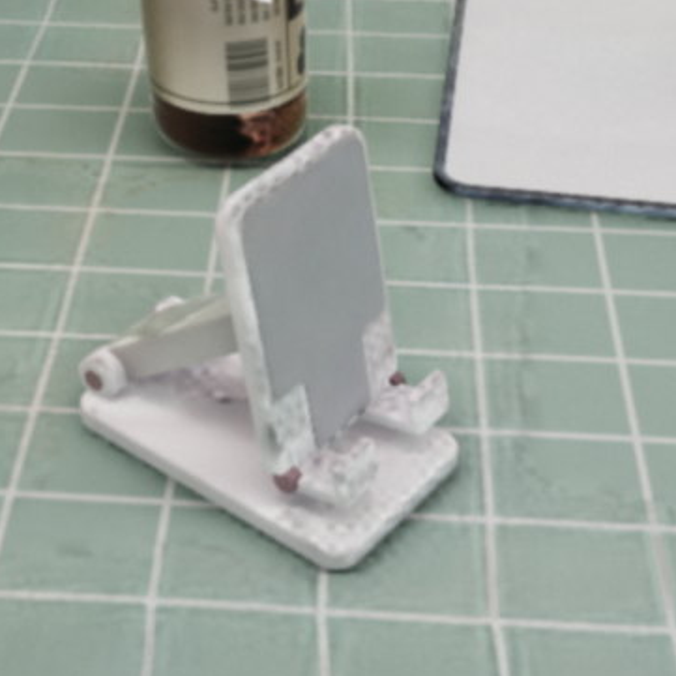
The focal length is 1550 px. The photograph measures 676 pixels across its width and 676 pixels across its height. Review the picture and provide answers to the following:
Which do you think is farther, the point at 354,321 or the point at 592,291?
the point at 592,291

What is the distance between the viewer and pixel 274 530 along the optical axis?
1.421ft

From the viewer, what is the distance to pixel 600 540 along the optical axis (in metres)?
0.442

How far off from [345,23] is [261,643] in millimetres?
365

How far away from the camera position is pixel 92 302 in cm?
52.3

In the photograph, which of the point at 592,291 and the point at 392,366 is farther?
the point at 592,291

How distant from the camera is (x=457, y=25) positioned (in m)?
0.687

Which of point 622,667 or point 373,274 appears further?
point 373,274

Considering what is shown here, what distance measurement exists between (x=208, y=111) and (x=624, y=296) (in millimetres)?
168

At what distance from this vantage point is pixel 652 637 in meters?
0.414

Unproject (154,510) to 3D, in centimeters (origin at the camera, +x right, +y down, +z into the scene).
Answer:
(-5.3, 4.9, 44.5)

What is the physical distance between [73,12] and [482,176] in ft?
0.739

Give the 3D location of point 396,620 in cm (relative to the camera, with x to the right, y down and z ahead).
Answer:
(1.5, 7.5, 41.5)

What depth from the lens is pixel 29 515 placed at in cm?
44.1

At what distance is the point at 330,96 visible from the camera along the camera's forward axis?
2.106 feet

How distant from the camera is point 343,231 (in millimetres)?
425

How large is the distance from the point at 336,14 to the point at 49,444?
0.311 metres
